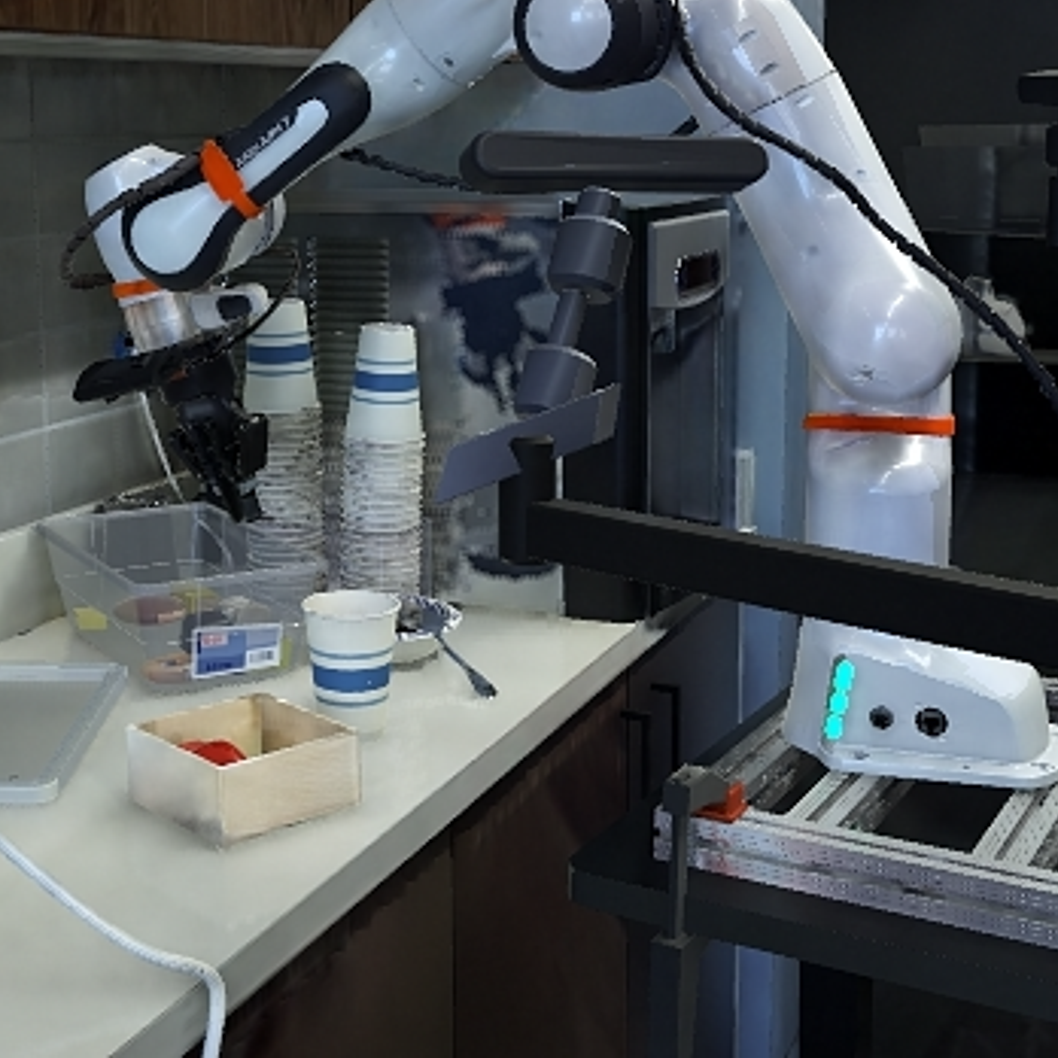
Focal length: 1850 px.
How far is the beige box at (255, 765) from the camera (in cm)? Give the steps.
Actual size ≈ 18.8 cm
Opposite edges: (131, 797), (358, 740)
Size in pixels = √((358 - 131)² + (797 - 740)²) = 234 px
Depth = focal length × actual size / size in pixels = 1850 × 18.8 / 234 = 148.6 cm
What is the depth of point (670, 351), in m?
2.128
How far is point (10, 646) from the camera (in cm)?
192.1
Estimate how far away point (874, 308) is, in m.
1.325
